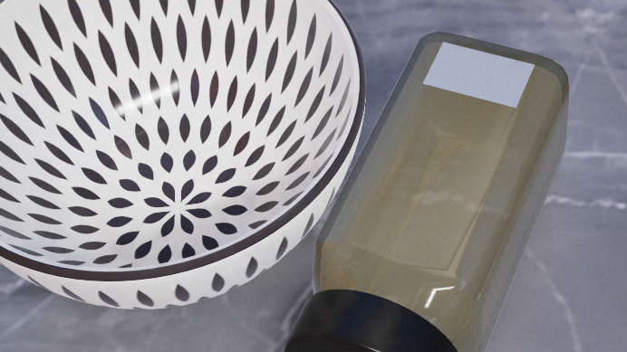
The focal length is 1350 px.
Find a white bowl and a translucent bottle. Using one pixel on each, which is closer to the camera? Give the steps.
White bowl: at (131, 196), depth ~ 39.0 cm
Translucent bottle: at (423, 221), depth ~ 33.1 cm
Depths: 33.1 < 39.0
Answer: translucent bottle
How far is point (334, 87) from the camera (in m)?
0.367
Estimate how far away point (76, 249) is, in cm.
37.1
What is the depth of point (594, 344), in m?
0.357
